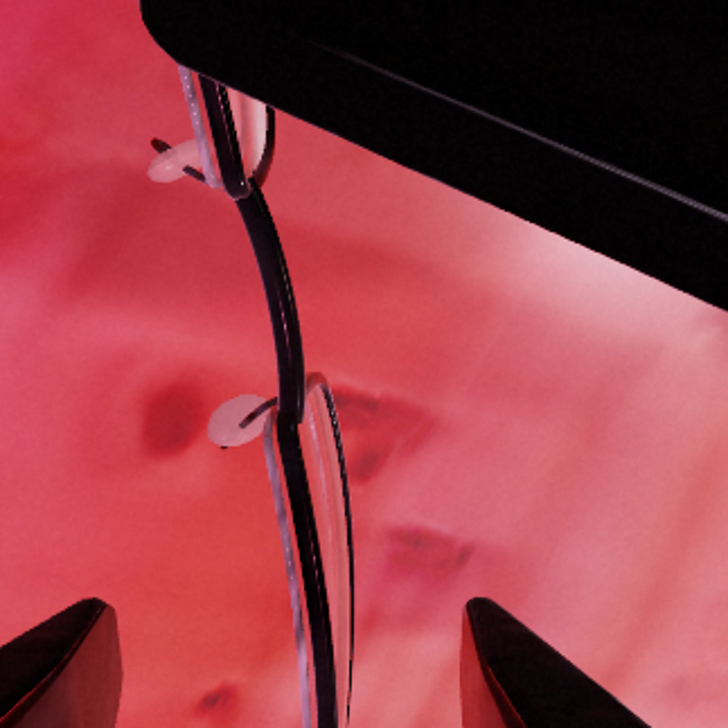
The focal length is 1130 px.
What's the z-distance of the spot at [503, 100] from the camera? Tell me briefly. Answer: 7.6 cm, roughly.
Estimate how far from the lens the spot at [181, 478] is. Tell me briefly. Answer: Looks like 32.9 cm.
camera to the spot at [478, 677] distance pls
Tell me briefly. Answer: 8.2 cm or so.
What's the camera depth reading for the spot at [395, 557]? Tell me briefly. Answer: Close to 37.9 cm.
